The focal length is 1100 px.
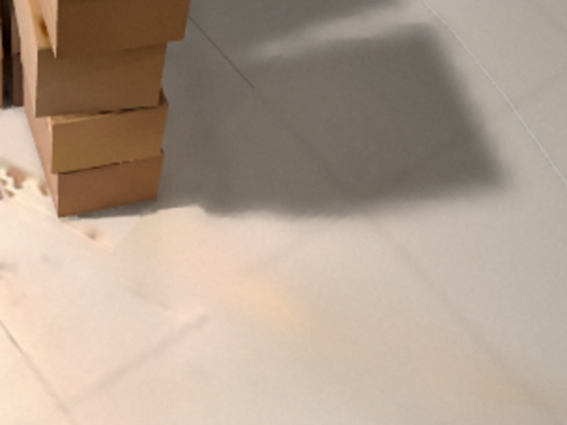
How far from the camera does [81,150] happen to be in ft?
6.874

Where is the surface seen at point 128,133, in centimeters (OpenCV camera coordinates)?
(-30.1, -15.1, 209.8)

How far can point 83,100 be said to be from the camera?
1975mm

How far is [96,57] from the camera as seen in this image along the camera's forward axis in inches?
73.87

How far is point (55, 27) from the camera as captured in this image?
69.04 inches

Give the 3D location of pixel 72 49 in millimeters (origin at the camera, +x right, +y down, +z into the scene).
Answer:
(-352, -269, 1801)

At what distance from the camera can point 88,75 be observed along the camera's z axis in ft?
6.285

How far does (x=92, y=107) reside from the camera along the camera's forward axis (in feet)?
6.572

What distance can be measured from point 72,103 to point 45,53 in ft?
0.535

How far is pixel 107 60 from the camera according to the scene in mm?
1894

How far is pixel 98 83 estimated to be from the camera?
1942mm

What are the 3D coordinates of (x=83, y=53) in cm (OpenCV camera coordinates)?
(-33.7, -26.6, 181.9)

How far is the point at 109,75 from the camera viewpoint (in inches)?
76.05
